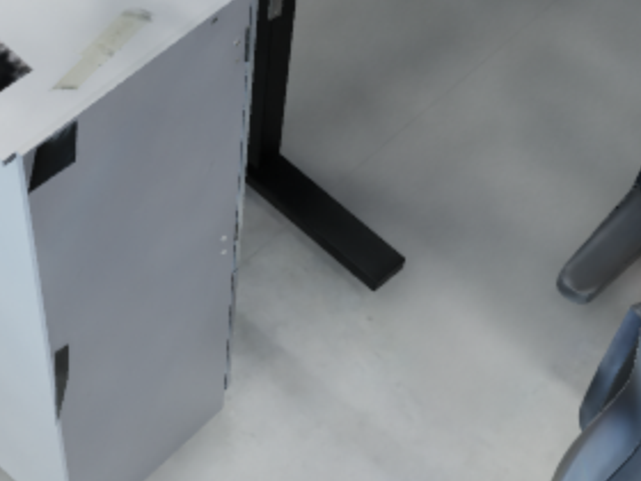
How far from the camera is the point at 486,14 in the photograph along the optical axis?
8.169 feet

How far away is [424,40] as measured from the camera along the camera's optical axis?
8.009ft

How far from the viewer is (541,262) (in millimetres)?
2189

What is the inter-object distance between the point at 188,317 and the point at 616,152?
0.953m

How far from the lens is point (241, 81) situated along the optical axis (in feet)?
4.643

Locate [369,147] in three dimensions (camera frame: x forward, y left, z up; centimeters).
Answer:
(229.1, -8.0, 15.0)

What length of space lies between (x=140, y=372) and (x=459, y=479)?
1.761 ft

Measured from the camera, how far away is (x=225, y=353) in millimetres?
1856

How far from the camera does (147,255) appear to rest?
4.869ft

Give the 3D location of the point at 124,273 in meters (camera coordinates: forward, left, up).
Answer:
(1.467, 0.207, -0.035)

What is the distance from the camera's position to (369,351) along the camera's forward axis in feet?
6.772

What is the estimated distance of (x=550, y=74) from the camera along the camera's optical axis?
2422 mm

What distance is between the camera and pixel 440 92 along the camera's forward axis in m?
2.374

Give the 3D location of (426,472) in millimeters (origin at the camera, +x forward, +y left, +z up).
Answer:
(1956, -151, -329)

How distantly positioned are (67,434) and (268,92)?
26.38 inches
